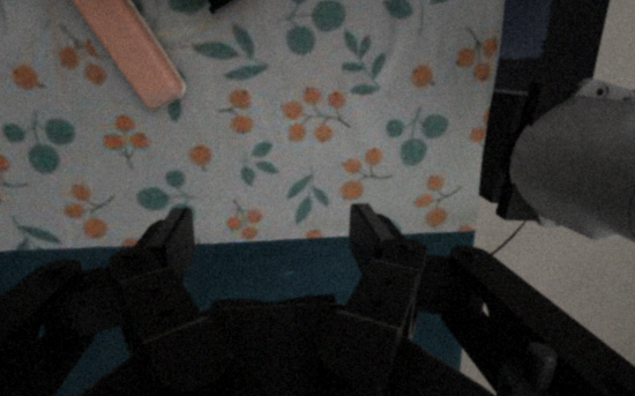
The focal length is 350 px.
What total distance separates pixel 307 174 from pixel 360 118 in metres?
0.093

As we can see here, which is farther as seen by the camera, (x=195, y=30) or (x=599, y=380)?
(x=195, y=30)

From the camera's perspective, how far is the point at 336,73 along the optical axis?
0.395m

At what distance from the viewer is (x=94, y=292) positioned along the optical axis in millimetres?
96

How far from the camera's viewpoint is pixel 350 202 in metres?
0.454

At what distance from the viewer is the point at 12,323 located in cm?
7.5

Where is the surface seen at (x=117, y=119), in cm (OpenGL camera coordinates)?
(-22.5, 8.9, -38.2)

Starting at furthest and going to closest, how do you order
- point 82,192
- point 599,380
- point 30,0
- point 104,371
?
point 104,371 → point 82,192 → point 30,0 → point 599,380

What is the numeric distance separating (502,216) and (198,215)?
39.2cm

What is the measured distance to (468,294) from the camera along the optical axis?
109mm

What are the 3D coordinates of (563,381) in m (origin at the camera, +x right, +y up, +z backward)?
(0.048, -0.036, -0.073)

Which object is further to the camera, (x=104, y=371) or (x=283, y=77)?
(x=104, y=371)

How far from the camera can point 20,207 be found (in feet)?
1.325

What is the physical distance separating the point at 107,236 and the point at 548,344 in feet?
1.545

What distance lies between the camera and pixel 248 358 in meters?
0.070

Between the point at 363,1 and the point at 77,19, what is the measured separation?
297mm

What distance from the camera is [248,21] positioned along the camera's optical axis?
0.364m
